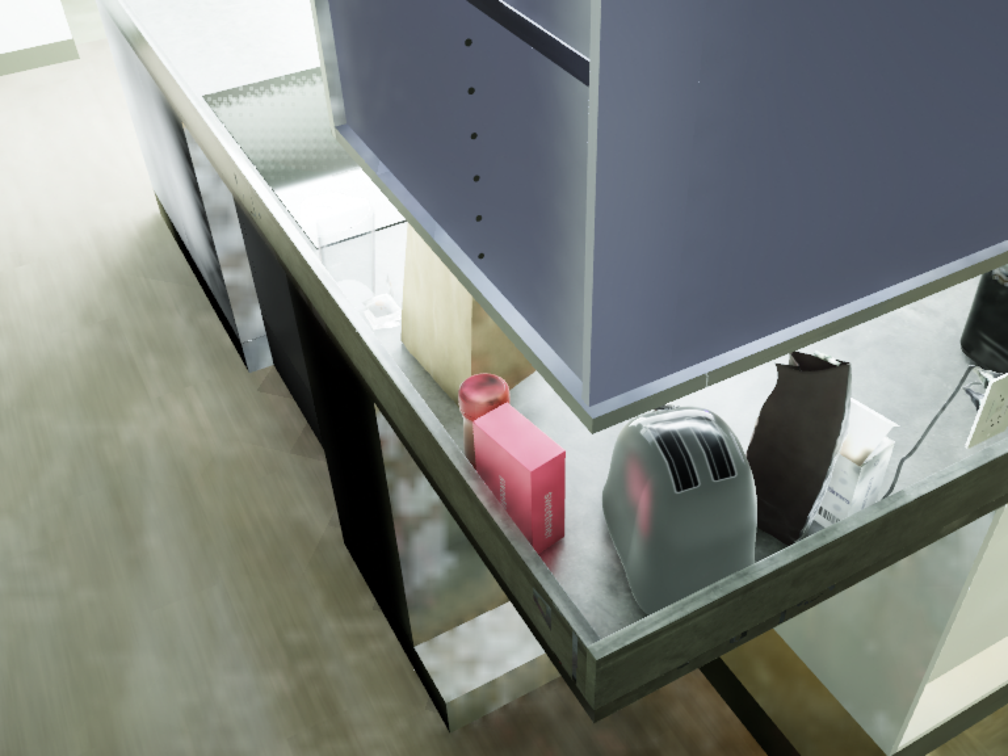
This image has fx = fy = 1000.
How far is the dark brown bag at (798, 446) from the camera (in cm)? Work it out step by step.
Physical size ≈ 11.0 cm
Endpoints: (753, 431), (837, 459)
Apparent size = √((837 − 753)² + (459 − 431)²) = 89 px
Distance = focal length × physical size ÷ apparent size = 1000 × 11.0 ÷ 89 = 123.6 cm
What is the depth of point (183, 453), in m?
2.745
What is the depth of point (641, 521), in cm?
123.1
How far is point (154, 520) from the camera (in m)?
2.565
